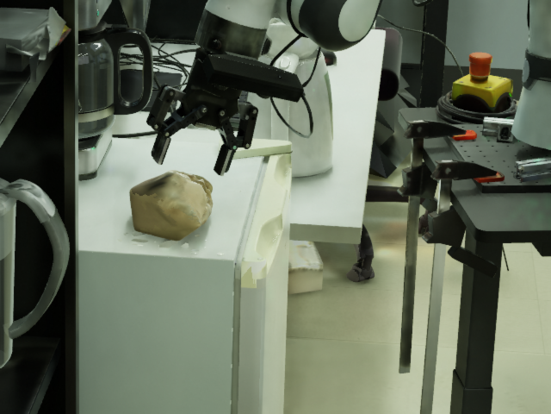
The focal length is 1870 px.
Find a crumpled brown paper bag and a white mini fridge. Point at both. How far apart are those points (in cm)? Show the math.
Crumpled brown paper bag: pixel (183, 193), depth ≈ 253.3 cm
White mini fridge: pixel (258, 282), depth ≈ 248.9 cm
Gap across the image ≈ 15.6 cm
Depth gap = 253.3 - 248.9 = 4.4 cm
Distance = √(gap across the image² + depth gap²) = √(15.6² + 4.4²) = 16.2 cm
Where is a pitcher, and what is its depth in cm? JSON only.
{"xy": [7, 270], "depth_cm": 237.5}
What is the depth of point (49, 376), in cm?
244.4
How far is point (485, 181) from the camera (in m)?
2.847
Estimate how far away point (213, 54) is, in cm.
238.9
